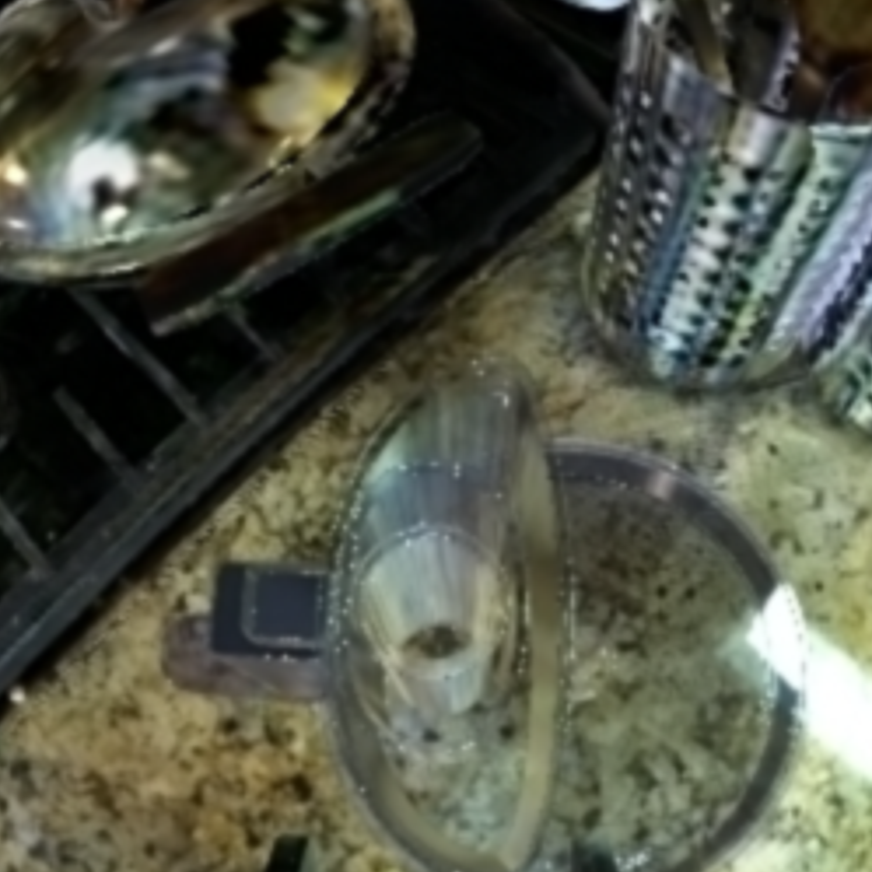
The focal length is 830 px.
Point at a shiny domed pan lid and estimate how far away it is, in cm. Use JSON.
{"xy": [82, 127], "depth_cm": 31.1}
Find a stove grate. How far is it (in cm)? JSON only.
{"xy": [351, 323], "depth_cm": 38.7}
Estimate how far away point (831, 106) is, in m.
0.256
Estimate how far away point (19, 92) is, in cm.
32.0
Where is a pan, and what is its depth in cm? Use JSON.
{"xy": [327, 187], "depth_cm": 28.2}
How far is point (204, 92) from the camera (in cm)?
31.9
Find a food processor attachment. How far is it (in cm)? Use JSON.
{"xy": [471, 702], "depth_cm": 20.0}
